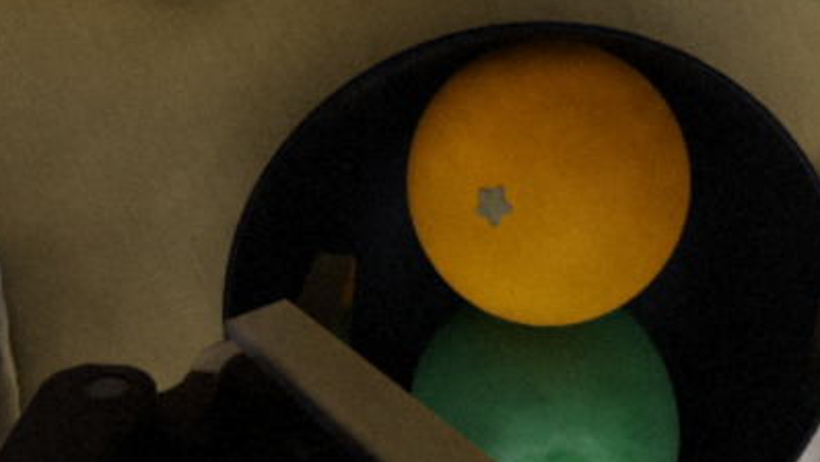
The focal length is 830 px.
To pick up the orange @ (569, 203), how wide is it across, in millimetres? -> 71 millimetres
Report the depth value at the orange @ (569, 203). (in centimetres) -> 19.4 centimetres
